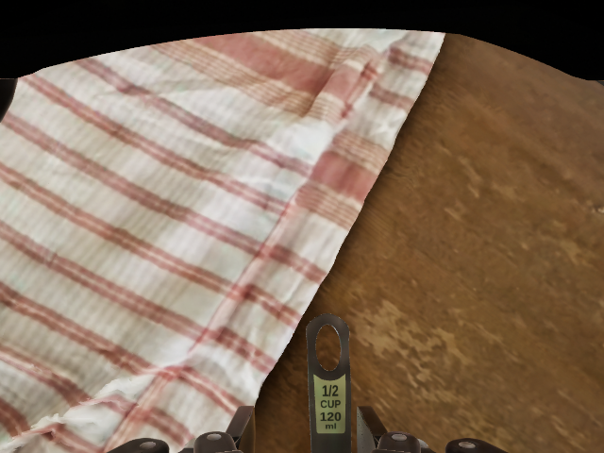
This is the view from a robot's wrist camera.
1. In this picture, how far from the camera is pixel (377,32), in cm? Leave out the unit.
27.5
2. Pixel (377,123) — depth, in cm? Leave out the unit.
26.9
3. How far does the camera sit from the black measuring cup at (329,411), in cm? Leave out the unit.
20.4
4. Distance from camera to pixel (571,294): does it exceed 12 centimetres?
Yes.
